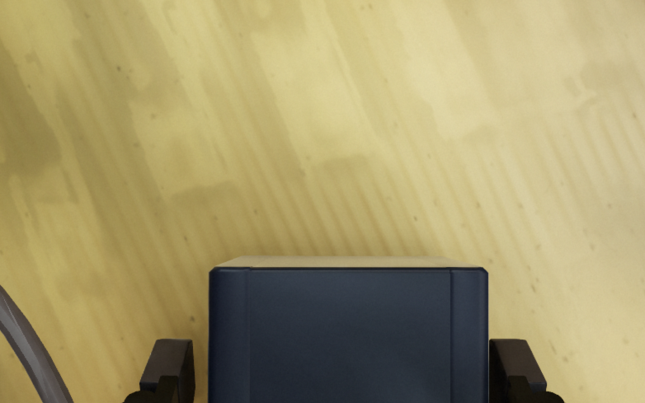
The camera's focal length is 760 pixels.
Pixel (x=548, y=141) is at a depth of 0.220 metres.
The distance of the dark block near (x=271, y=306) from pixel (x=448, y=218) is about 0.080 metres.
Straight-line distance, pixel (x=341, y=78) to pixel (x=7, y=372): 0.129 metres.
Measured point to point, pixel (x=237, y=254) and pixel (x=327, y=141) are 0.042 metres apart.
